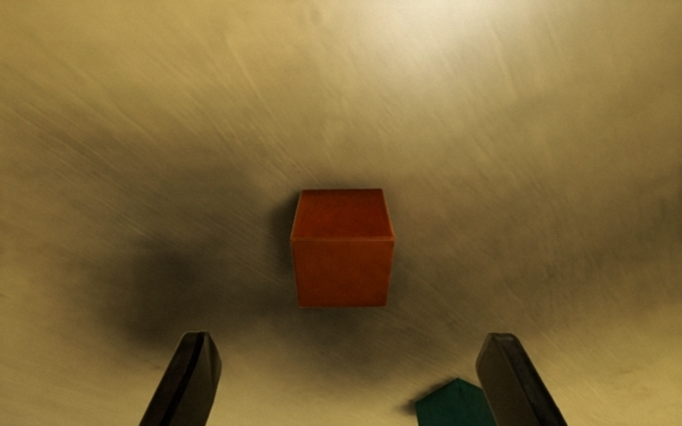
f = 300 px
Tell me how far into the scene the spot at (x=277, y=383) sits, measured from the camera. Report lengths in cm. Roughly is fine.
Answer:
24 cm.
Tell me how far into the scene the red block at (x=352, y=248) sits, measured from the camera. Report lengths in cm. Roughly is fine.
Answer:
11 cm.
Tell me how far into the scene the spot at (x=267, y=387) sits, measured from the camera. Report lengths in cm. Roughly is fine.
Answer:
24 cm.
